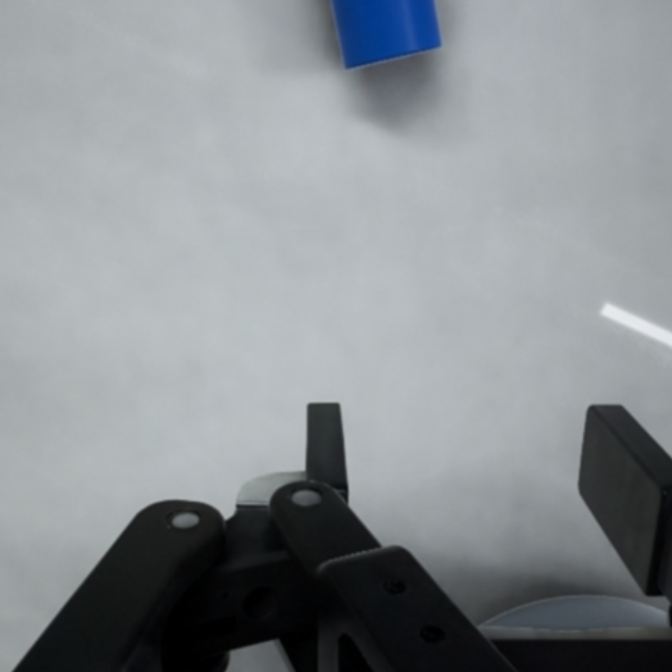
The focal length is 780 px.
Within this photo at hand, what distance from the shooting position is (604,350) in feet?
0.913

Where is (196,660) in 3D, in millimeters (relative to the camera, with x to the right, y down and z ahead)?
(-21, 50, 120)

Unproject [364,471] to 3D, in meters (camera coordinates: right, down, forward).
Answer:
(0.010, 0.050, 0.290)

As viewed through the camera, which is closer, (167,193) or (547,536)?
(167,193)

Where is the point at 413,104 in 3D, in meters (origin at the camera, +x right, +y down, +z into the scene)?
(0.025, -0.074, 0.252)

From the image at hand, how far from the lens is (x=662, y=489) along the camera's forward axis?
13.3 centimetres

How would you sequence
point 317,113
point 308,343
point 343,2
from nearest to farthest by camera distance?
point 343,2
point 317,113
point 308,343

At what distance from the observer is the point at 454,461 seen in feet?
0.950

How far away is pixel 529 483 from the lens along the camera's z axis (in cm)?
29.3

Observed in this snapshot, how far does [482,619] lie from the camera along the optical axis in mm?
310

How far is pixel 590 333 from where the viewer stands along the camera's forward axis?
0.906 feet

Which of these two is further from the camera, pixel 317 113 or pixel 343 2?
pixel 317 113

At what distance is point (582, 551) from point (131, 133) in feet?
0.737

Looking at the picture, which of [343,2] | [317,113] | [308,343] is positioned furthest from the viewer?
[308,343]

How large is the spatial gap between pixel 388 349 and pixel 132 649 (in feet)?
0.630

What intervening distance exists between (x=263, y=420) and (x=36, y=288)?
3.59 inches

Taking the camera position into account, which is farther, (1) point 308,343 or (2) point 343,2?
(1) point 308,343

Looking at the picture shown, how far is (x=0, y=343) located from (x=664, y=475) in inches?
8.72

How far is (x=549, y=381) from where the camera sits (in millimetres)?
281

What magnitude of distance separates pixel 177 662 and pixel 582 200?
0.663 feet

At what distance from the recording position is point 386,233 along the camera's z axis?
26.4cm

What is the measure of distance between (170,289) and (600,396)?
157 mm

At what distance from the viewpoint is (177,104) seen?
0.818 feet
